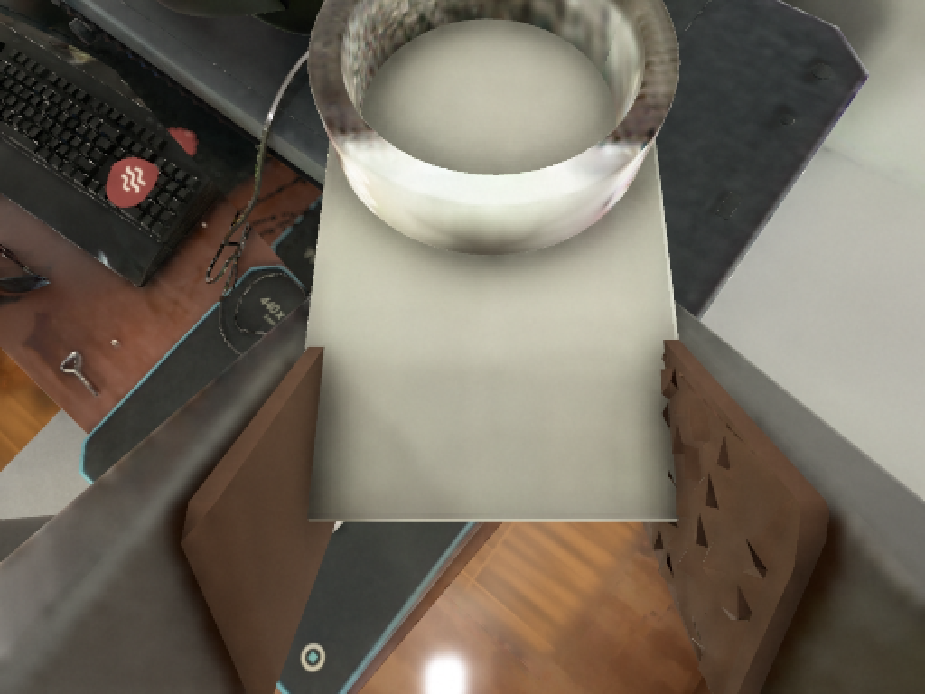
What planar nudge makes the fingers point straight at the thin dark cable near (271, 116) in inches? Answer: 3.4 in left, 1.6 in up.
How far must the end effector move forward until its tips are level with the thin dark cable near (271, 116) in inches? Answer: 5.7 in.
